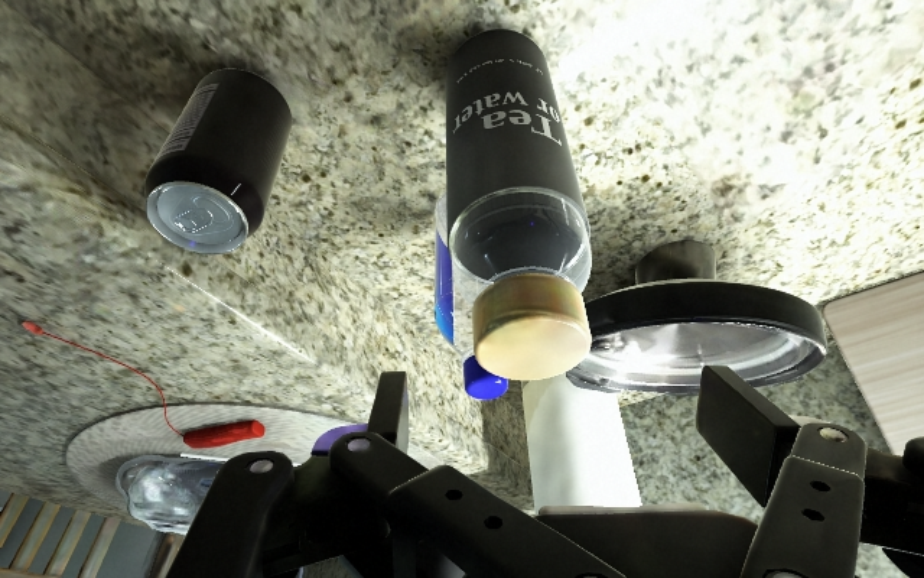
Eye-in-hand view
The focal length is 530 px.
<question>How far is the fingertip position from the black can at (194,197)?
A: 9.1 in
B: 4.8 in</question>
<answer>A</answer>
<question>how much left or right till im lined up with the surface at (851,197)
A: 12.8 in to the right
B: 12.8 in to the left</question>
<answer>A</answer>
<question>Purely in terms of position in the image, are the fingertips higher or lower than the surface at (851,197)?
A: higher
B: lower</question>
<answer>B</answer>
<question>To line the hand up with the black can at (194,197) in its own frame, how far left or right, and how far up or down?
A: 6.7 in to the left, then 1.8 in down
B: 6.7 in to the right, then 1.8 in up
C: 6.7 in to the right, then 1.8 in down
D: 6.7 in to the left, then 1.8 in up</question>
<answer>D</answer>
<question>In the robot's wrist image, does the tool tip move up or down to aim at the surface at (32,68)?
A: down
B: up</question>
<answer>B</answer>
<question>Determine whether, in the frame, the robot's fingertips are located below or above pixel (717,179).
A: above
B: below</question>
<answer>B</answer>
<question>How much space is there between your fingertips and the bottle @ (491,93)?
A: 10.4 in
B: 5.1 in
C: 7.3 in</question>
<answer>C</answer>
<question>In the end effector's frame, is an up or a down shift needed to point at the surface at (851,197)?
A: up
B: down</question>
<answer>A</answer>
